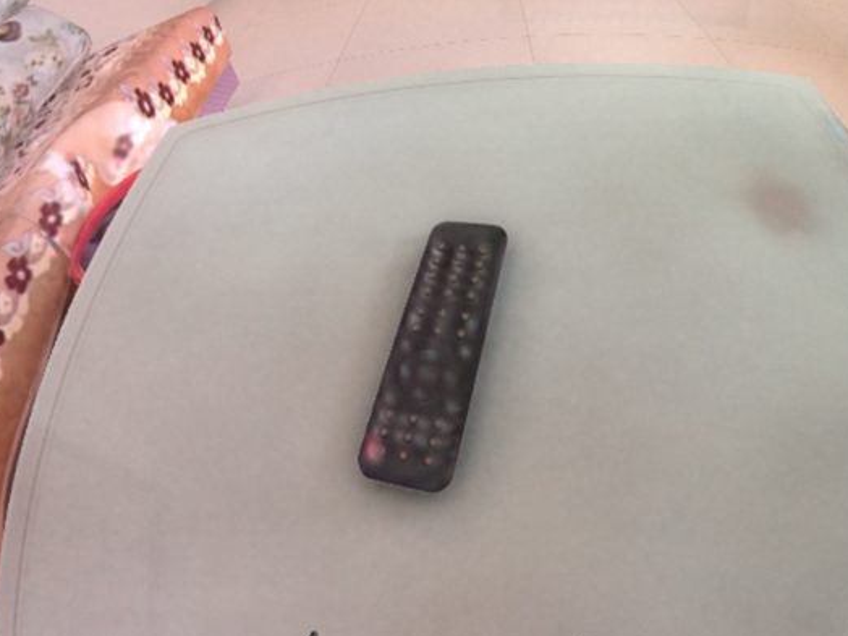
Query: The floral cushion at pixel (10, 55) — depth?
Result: 67.9 centimetres.
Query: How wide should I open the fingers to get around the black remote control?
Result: 4.6 centimetres.
